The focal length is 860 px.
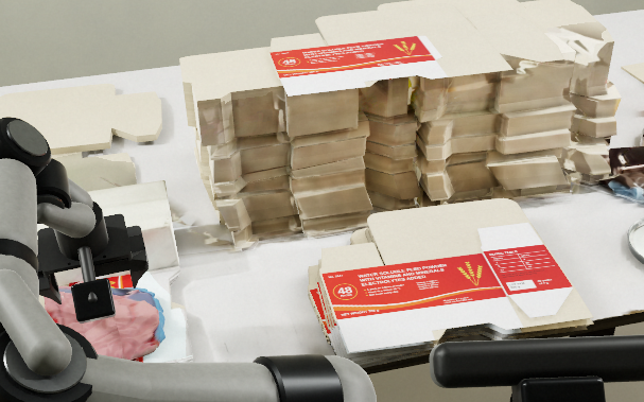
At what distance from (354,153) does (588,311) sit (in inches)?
15.51

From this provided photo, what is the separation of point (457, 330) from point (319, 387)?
386mm

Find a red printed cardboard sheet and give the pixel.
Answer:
[463, 262]

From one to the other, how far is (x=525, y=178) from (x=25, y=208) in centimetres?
80.1

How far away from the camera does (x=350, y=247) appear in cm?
120.9

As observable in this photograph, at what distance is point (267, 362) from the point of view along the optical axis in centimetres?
74.8

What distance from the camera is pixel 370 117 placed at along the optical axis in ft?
4.24

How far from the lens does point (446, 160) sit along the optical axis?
4.322 feet

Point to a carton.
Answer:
[367,37]

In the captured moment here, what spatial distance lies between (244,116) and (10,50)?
4.087 ft

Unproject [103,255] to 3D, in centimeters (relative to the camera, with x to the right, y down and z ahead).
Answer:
(-25.2, 6.2, 98.4)

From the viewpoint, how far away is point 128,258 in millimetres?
992

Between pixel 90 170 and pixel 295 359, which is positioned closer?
pixel 295 359

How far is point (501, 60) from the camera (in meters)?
1.24

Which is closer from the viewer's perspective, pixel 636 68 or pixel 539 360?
pixel 539 360

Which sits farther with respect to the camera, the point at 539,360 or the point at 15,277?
the point at 15,277

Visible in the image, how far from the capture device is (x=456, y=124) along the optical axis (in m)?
1.29

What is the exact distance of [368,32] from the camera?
1340mm

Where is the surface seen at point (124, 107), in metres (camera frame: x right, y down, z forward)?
(-0.380, -0.180, 1.647)
